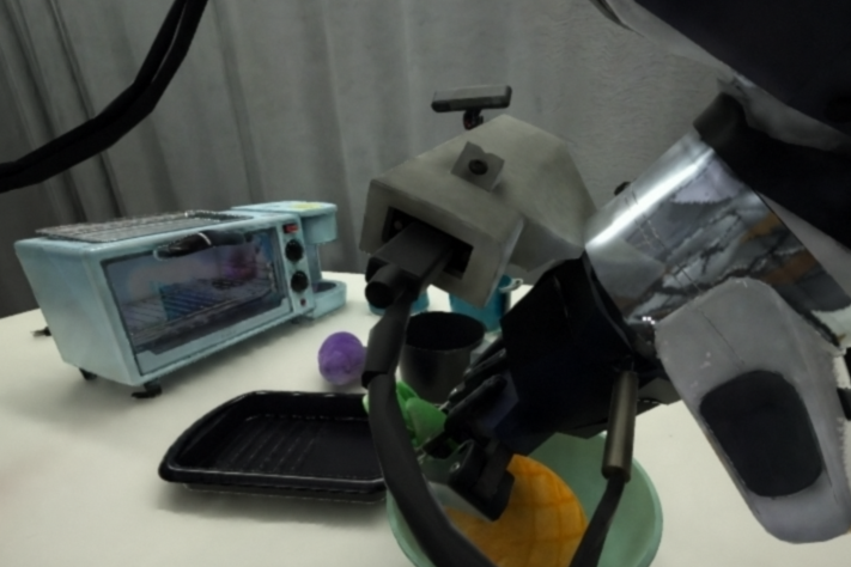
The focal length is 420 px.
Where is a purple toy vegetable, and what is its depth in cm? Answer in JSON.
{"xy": [335, 348], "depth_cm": 55.2}
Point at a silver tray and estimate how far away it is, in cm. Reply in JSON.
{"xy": [92, 237], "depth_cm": 56.5}
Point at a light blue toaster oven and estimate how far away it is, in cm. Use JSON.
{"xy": [239, 287], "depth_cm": 64.4}
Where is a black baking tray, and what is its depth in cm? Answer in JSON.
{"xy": [334, 434], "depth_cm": 46.5}
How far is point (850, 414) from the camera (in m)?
0.115
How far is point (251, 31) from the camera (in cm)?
119.0
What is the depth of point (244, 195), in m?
1.388
